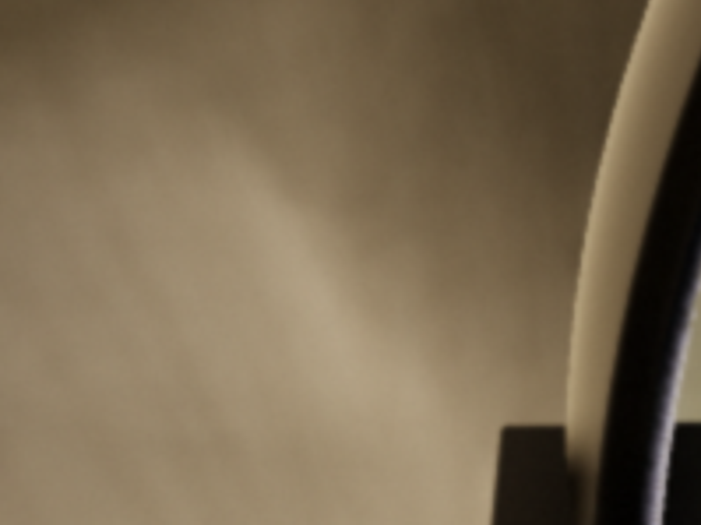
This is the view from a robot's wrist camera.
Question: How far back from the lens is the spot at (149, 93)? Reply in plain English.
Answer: Around 206 millimeters.

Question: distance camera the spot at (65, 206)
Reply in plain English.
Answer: Estimated at 207 millimeters.

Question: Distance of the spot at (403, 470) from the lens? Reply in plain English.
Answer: Roughly 239 millimeters from the viewpoint.

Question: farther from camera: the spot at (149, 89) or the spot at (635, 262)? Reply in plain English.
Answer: Probably the spot at (149, 89).

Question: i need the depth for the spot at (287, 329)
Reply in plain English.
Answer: It's 224 millimeters away.

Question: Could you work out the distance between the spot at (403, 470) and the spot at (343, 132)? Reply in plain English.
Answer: Straight line: 49 millimeters.

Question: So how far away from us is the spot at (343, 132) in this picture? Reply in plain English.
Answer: That's 217 millimeters.

